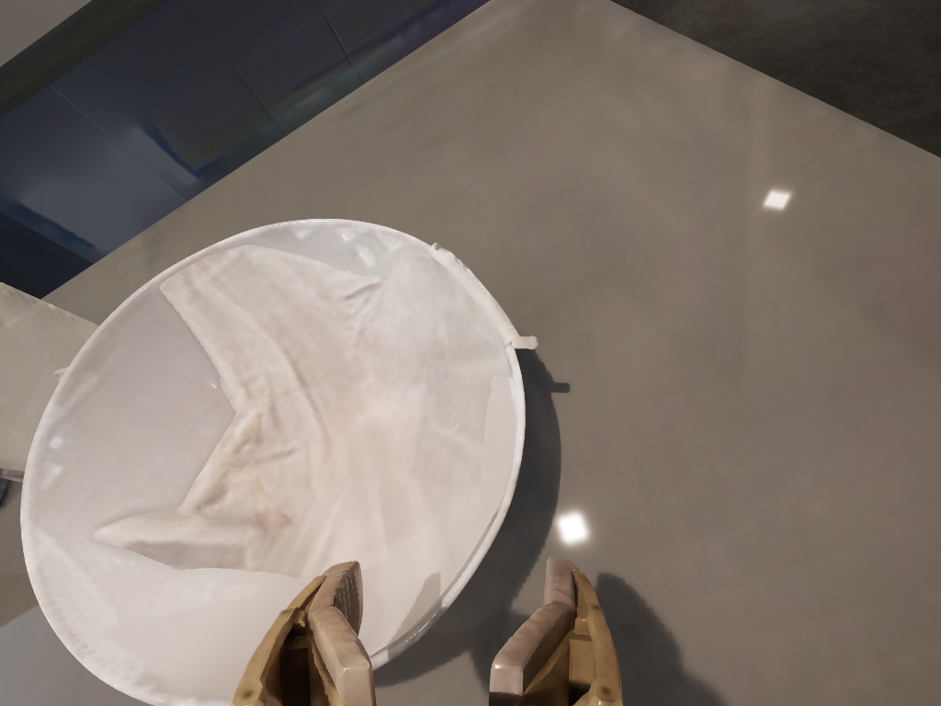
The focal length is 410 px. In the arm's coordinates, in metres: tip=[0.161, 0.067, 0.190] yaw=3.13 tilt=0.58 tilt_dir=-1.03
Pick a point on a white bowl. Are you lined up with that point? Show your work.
White bowl: pixel (147, 631)
Spot straight below the gripper: (516, 571)
Gap right in the picture ≈ -0.190 m
Gap up in the picture ≈ -0.028 m
Picture right, in the arm's axes = (cos(yaw), sin(yaw)) = (cos(3.13), sin(3.13)) = (-1.000, 0.012)
Picture up, in the arm's axes = (-sin(yaw), cos(yaw)) = (-0.012, -1.000)
Move = gap right * picture right + gap up * picture up = -0.190 * (-1.000, 0.012) + (-0.028) * (-0.012, -1.000) = (0.190, 0.026) m
Goal = tip + move = (0.161, 0.067) + (0.190, 0.026) = (0.351, 0.093) m
Distance to move = sqrt(0.190^2 + 0.026^2) = 0.192 m
Lined up (within 0.02 m)? 0.192 >= 0.02, so no
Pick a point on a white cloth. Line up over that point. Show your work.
White cloth: pixel (294, 339)
Spot straight below the gripper: (516, 571)
Gap right in the picture ≈ -0.177 m
Gap up in the picture ≈ 0.186 m
Picture right, in the arm's axes = (cos(yaw), sin(yaw)) = (cos(3.13), sin(3.13)) = (-1.000, 0.012)
Picture up, in the arm's axes = (-sin(yaw), cos(yaw)) = (-0.012, -1.000)
Move = gap right * picture right + gap up * picture up = -0.177 * (-1.000, 0.012) + 0.186 * (-0.012, -1.000) = (0.175, -0.188) m
Goal = tip + move = (0.161, 0.067) + (0.175, -0.188) = (0.336, -0.121) m
Distance to move = sqrt(0.175^2 + (-0.188)^2) = 0.257 m
Lined up already (within 0.02 m)? 0.257 >= 0.02, so no
